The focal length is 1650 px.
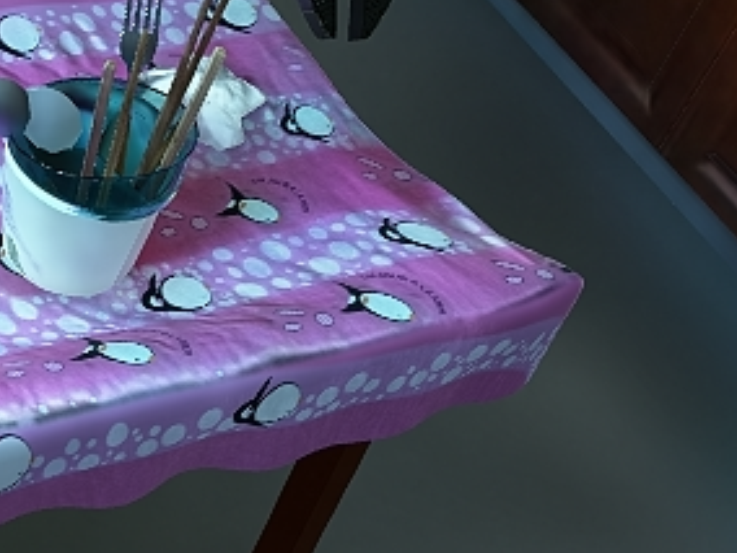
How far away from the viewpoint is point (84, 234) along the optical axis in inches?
43.64

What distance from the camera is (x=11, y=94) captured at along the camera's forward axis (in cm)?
107.7

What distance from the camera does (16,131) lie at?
1094 mm

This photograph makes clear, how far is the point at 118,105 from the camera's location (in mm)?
1176

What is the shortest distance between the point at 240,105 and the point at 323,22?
16.1 centimetres

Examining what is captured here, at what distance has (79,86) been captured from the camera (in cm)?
116.1

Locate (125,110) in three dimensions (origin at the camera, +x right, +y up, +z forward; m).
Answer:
(-0.155, 0.106, 1.050)

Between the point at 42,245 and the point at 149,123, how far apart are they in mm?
120

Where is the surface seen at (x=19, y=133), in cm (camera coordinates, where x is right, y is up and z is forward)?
(-23.3, 9.6, 109.7)

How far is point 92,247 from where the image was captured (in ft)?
3.680

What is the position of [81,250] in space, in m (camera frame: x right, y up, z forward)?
(-0.197, 0.018, 1.123)

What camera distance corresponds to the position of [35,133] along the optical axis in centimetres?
110.5

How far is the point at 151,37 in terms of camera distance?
114.2 centimetres

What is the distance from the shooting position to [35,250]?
44.78 inches
